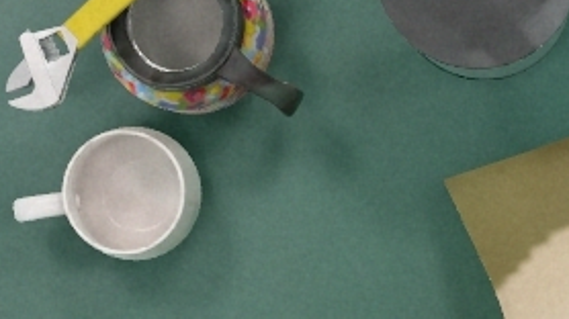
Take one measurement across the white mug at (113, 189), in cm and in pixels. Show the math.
True size ≈ 8.8 cm
Endpoints: (92, 246), (137, 126)
Size in the image = √((137 − 92)² + (246 − 126)²) = 128 px
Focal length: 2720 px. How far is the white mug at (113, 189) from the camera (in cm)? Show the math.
Depth = focal length × true size / size in the image = 2720 × 8.8 / 128 = 187.0 cm
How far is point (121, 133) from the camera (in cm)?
187.6
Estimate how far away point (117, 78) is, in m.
1.968
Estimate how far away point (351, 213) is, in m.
1.929
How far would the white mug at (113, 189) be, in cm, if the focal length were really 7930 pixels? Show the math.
Depth = focal length × true size / size in the image = 7930 × 8.8 / 128 = 545.2 cm
